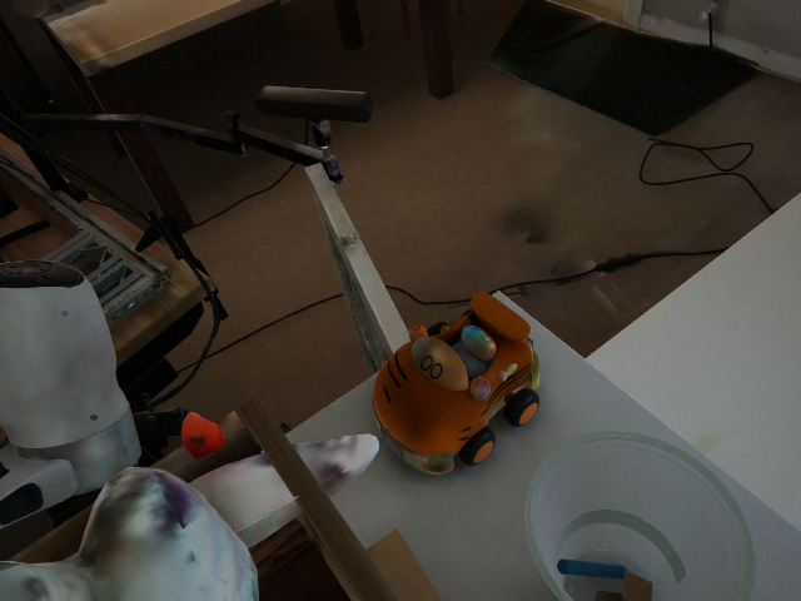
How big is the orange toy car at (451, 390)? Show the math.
Actual size: about 12.4 cm
Edges: (389, 445), (527, 323)
Size in pixels = sqrt((527 - 389)^2 + (445 - 323)^2) = 184 px
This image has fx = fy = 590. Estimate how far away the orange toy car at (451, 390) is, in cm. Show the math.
Distance = focal length * actual size / size in pixels = 590 * 12.4 / 184 = 39.8 cm
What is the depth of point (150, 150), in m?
2.149
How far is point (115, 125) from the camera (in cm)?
109.6
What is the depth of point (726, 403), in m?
0.634
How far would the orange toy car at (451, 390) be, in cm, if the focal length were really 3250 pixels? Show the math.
Distance = focal length * actual size / size in pixels = 3250 * 12.4 / 184 = 219.0 cm
